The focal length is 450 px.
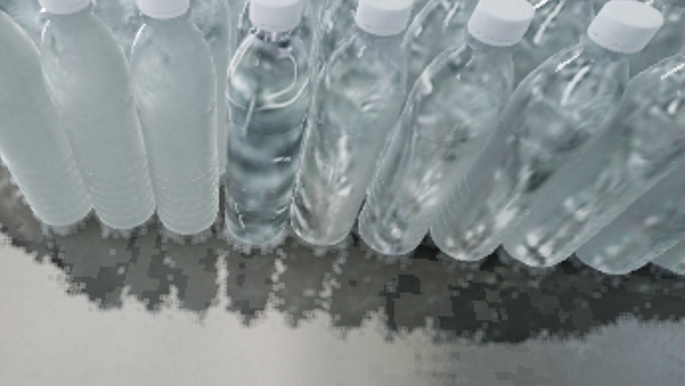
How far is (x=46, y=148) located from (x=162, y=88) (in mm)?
116

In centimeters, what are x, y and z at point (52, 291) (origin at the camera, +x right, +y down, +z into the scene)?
(-24.1, 8.1, 31.8)

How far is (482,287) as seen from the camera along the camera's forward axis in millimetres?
418

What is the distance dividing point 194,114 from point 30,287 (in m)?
0.209

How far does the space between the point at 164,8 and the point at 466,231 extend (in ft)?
0.930

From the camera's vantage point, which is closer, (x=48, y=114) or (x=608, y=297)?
(x=48, y=114)

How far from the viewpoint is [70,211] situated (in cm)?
34.6

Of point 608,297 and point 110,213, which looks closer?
point 110,213

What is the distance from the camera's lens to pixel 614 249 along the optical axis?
0.430 m

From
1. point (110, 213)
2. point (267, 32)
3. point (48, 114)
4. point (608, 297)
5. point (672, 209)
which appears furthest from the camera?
point (608, 297)

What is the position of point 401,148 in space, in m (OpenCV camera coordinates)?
(0.034, -0.029, 0.337)

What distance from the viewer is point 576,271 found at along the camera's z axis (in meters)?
0.451

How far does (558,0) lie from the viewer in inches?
13.51

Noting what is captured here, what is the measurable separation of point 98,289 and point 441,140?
0.927ft

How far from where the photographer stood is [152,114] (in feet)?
0.906

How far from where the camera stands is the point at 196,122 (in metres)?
0.291

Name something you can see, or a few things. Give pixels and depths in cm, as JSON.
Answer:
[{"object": "filled bottle", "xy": [594, 96], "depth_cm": 30.6}, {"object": "clear water bottle", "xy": [265, 62], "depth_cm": 26.4}]

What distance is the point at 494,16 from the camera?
0.890 feet
